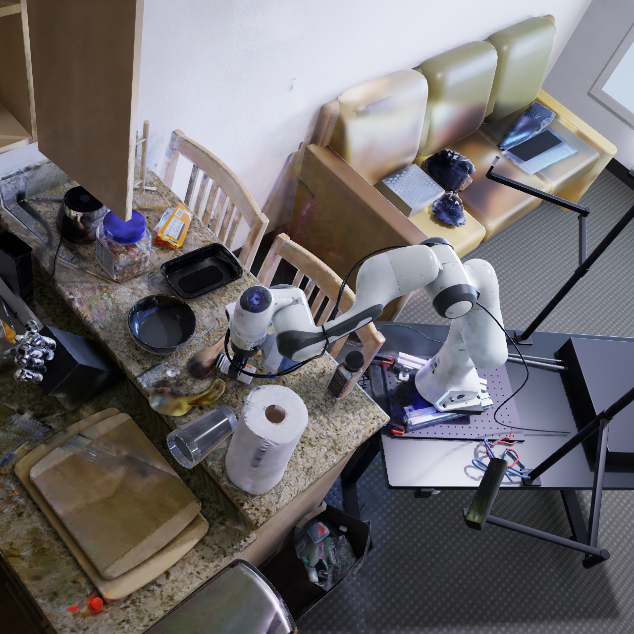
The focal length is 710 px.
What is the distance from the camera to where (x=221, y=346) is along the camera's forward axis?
197.1 centimetres

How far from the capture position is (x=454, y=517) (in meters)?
2.914

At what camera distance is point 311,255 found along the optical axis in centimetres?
216.4

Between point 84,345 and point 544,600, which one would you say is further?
point 544,600

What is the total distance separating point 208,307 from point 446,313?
0.716 m

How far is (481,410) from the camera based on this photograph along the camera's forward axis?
226.1cm

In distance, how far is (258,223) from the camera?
2.215m

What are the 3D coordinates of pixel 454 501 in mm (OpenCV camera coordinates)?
(573, 764, 2959)

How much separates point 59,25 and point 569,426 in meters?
1.950

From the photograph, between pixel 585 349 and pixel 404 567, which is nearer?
pixel 585 349

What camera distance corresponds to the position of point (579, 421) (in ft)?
7.984

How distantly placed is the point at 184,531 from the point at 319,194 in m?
1.724

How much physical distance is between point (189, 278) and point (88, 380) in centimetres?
43.3

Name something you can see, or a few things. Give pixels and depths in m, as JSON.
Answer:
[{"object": "white paper towel roll", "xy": [264, 456], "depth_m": 1.591}, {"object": "patterned box", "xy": [418, 184], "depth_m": 3.288}, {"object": "wooden chair", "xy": [326, 285], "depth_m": 2.158}, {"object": "wooden cutting board", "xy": [115, 459], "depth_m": 1.811}]

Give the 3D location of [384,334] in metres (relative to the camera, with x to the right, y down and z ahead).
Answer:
(0.230, 0.060, 2.444)

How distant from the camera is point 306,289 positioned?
2.227m

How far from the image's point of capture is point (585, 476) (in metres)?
2.312

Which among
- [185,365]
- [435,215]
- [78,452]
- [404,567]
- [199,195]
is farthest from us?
[435,215]
